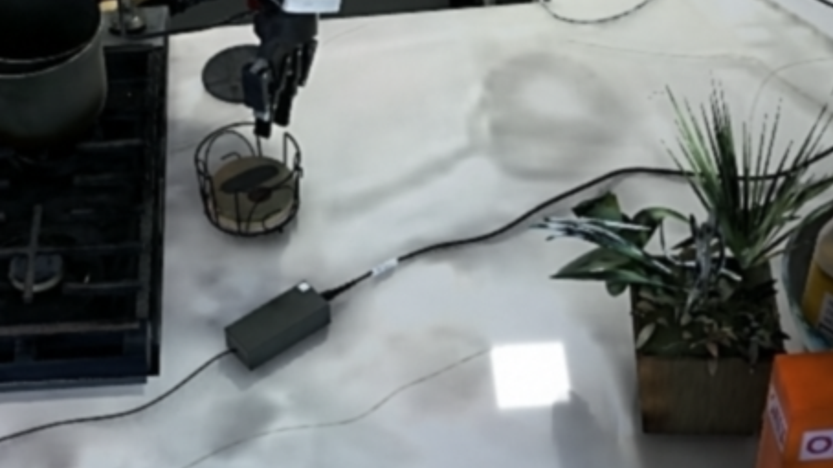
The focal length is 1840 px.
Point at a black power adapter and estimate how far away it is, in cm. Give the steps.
Position in the image: (276, 322)
Endpoints: (233, 352), (322, 298)
Span in pixels = √((322 - 233)² + (352 - 298)²) = 104 px
Real span ≈ 11.5 cm
Depth = focal length × real span / span in pixels = 1840 × 11.5 / 104 = 203.5 cm
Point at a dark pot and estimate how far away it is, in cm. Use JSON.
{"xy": [15, 19], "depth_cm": 228.8}
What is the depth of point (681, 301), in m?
1.796
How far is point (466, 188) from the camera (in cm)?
215.6
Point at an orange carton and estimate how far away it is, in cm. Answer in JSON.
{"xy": [806, 461], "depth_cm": 165.9}
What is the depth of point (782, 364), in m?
1.651
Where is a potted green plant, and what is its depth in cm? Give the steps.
Position in the image: (727, 362)
Endpoints: (545, 216), (775, 294)
Span in pixels = √((775 - 545)² + (294 - 216)²) = 243 px
Real span ≈ 23.3 cm
Depth = focal length × real span / span in pixels = 1840 × 23.3 / 243 = 176.4 cm
